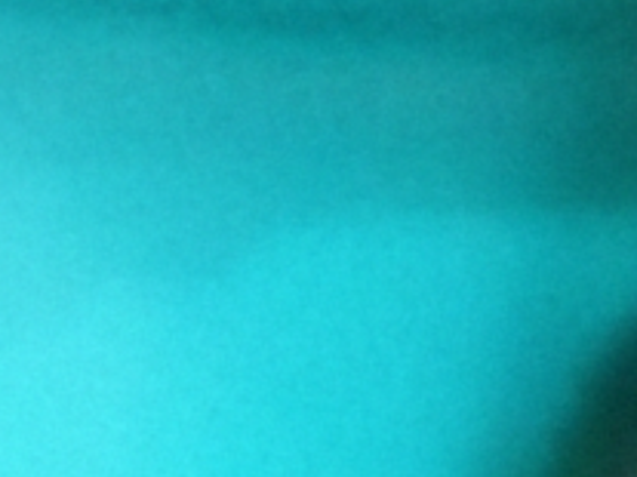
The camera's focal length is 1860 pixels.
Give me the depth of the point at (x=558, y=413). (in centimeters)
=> Approx. 16.6 centimeters
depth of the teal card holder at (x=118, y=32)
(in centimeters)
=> Approx. 14.5 centimeters
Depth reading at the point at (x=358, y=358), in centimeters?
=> Approx. 16.2 centimeters
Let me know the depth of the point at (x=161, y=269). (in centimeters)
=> Approx. 15.6 centimeters
